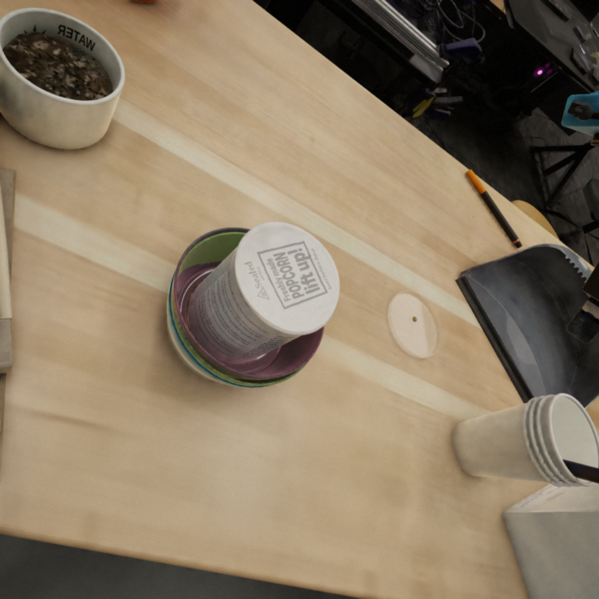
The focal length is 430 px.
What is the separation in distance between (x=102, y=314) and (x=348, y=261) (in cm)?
25.6

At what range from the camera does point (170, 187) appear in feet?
1.238

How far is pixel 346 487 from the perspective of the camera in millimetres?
368

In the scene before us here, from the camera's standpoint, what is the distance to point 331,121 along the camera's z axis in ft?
1.769

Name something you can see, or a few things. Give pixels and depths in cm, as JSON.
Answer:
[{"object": "clear lid", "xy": [423, 343], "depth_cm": 48.4}, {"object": "stacked white cups", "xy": [536, 443], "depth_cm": 37.3}]

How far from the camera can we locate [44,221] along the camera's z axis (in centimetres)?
31.0

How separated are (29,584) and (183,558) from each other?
97.7cm

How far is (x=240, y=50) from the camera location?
491mm

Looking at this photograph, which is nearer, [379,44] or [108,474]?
[108,474]

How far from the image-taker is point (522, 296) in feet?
2.069

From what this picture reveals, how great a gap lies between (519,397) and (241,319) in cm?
43.8

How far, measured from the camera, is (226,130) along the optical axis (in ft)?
1.433

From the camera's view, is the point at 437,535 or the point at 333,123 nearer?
the point at 437,535

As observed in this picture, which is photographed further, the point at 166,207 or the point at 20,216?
the point at 166,207

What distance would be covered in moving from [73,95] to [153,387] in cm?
22.1

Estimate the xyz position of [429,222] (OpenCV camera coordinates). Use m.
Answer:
(0.174, -0.103, 0.579)

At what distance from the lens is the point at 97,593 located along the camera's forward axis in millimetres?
1021

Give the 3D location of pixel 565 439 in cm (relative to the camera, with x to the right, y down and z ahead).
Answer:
(25.9, 13.6, 41.9)
